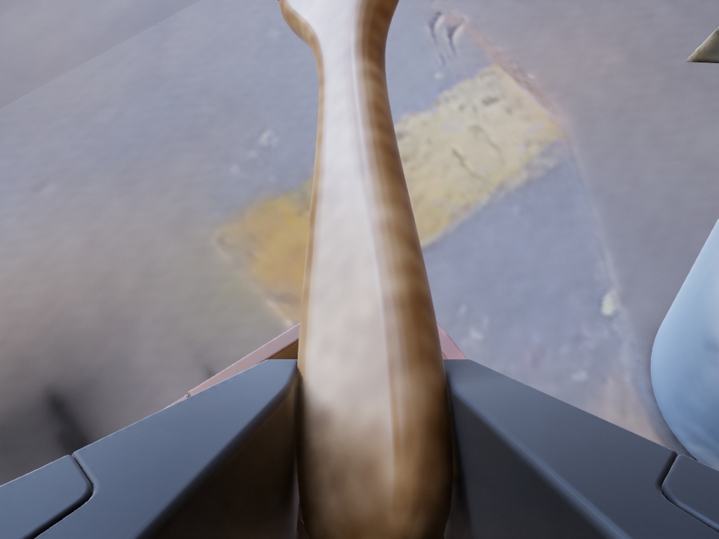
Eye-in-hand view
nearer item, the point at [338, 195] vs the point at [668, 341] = the point at [338, 195]
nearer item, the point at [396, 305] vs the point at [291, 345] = the point at [396, 305]
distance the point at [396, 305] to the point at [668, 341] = 26 in
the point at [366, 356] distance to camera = 3 in
